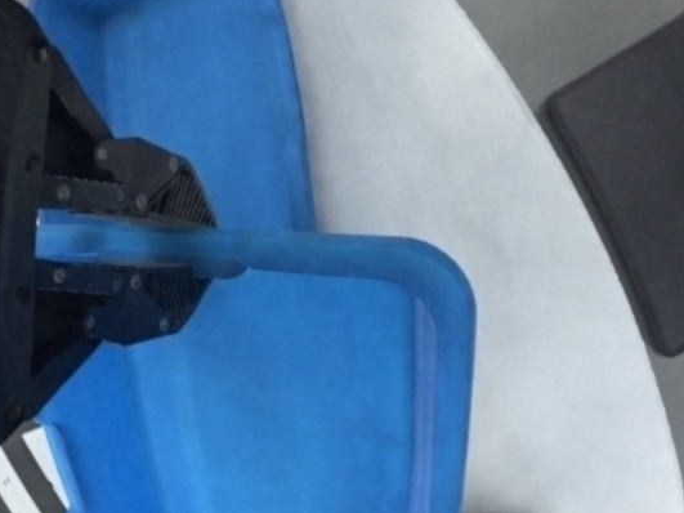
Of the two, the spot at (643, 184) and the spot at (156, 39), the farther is the spot at (643, 184).
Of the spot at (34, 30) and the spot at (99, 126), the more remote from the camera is the spot at (99, 126).
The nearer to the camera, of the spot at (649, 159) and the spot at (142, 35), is the spot at (142, 35).
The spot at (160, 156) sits 13.9 cm from the camera.
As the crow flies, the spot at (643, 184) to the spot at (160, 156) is 81.4 cm.
